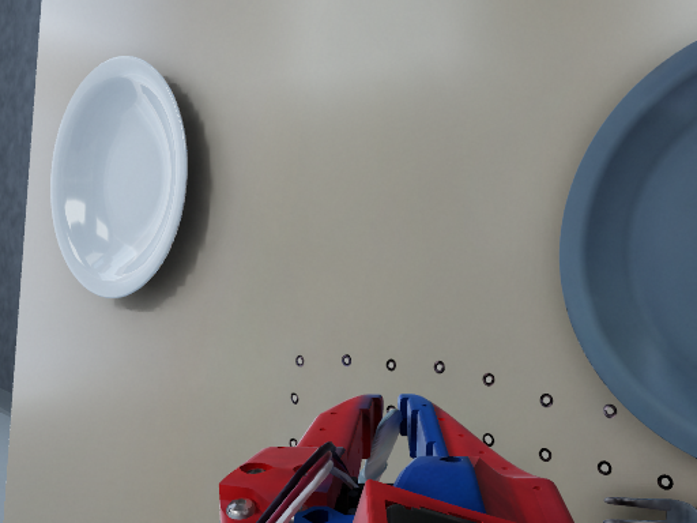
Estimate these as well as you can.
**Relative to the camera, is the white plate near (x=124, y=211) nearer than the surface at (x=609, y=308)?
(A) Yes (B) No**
(B) No

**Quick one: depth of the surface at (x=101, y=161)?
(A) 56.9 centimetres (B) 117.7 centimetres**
(A) 56.9 centimetres

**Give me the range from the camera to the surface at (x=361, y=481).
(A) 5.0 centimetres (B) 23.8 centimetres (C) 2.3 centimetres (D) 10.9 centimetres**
(B) 23.8 centimetres

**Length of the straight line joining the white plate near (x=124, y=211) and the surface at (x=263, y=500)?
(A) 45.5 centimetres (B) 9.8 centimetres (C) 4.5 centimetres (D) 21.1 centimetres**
(A) 45.5 centimetres

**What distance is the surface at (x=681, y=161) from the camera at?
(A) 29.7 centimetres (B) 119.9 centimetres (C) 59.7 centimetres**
(A) 29.7 centimetres

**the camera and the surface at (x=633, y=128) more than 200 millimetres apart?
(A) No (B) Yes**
(B) Yes

